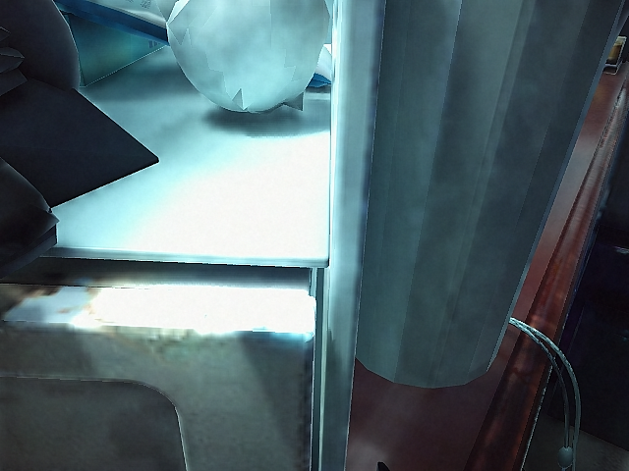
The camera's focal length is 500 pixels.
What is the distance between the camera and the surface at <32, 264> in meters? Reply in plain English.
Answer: The depth is 0.08 m.
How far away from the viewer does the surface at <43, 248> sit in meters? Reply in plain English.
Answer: Depth: 0.06 m.
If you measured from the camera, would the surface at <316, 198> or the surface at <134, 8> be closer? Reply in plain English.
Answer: The surface at <316, 198>, by the look of it.
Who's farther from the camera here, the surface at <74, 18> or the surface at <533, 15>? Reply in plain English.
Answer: I'd go with the surface at <74, 18>.
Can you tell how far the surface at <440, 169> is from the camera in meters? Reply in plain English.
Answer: It's roughly 0.08 m from the lens.
